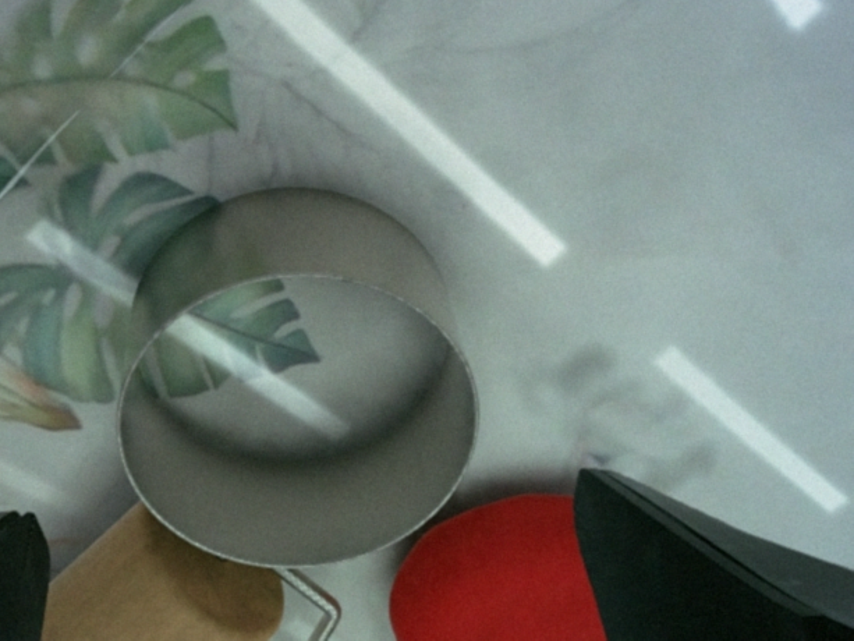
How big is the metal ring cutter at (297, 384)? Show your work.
Physical span ≈ 7.7 cm
Opposite edges: (297, 186), (297, 568)
Apparent span = 568 - 186 = 382 px
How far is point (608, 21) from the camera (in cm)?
16.9
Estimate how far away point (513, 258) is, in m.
0.192
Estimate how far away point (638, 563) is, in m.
0.121
